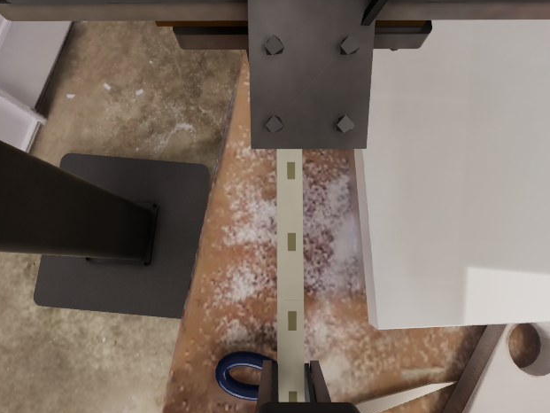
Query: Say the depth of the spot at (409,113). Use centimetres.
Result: Around 17.6 cm
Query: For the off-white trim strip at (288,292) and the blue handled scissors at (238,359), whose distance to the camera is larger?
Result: The blue handled scissors
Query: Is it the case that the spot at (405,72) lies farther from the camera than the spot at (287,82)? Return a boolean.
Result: True
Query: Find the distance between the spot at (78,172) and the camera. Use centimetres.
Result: Around 102.5 cm
